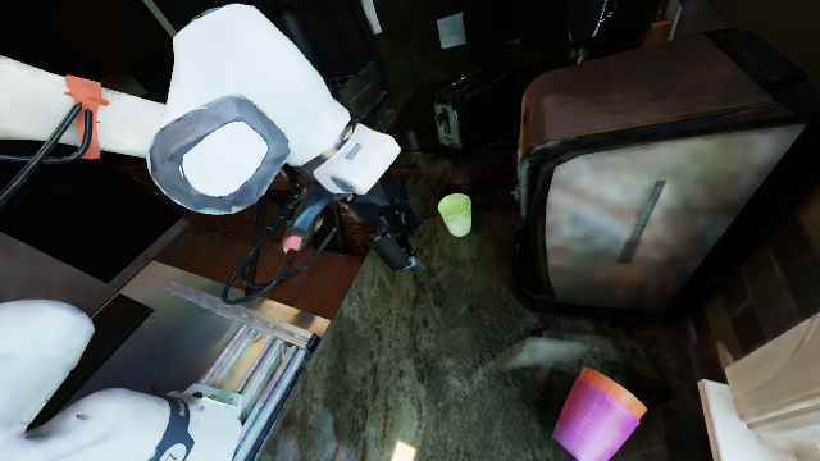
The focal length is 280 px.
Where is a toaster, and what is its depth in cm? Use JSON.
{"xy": [491, 100], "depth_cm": 78.7}
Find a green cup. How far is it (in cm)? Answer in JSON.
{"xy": [459, 218], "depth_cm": 62.3}
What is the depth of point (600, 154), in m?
0.261
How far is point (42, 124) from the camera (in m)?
0.249
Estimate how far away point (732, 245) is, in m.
0.358
